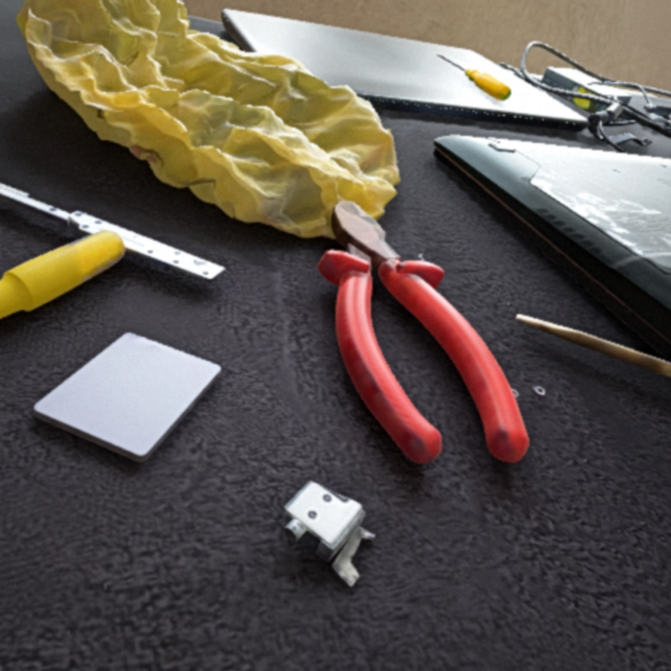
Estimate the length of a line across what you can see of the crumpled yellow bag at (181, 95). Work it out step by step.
Physical size ≈ 22.1 cm
Endpoints: (19, 11), (387, 203)
Size in pixels = √((387 − 19)² + (203 − 11)²) = 415 px
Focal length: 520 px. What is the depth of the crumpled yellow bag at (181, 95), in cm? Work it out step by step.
Distance from the camera = focal length × physical size ÷ size in pixels = 520 × 22.1 ÷ 415 = 27.7 cm
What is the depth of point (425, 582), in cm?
13.3
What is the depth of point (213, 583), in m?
0.12
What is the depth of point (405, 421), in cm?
15.8
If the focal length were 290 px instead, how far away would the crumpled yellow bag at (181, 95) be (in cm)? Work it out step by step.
Distance from the camera = focal length × physical size ÷ size in pixels = 290 × 22.1 ÷ 415 = 15.4 cm
